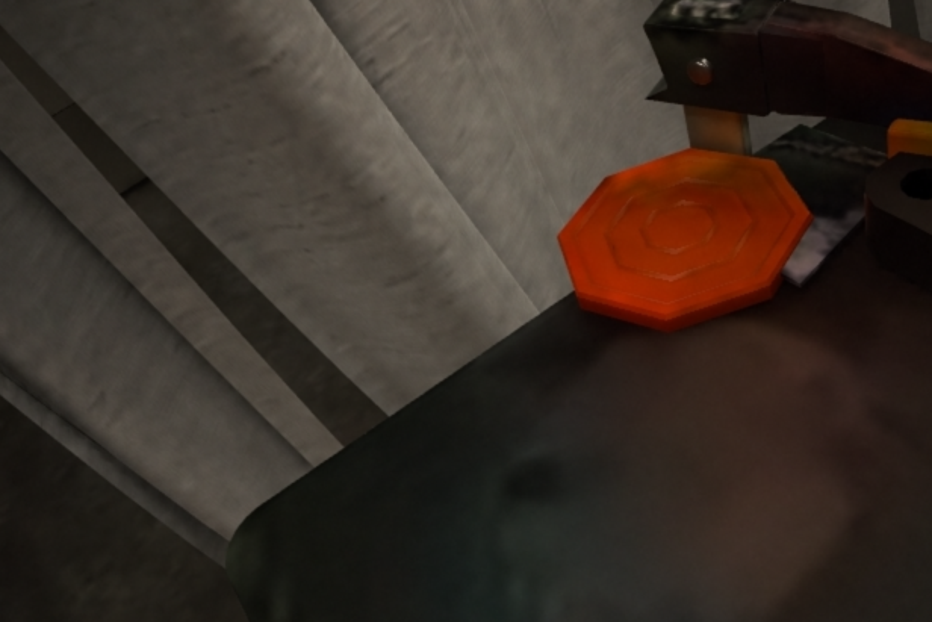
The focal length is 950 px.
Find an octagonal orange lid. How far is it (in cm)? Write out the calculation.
Pixel: (646, 270)
Edge pixels: (570, 276), (801, 199)
Span in pixels = sqrt((801 - 570)^2 + (276 - 199)^2) = 243 px
True span ≈ 6.3 cm
Depth = focal length * true span / span in pixels = 950 * 6.3 / 243 = 24.6 cm
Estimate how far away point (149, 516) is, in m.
1.40
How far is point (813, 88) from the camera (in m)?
0.24
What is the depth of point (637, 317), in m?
0.24
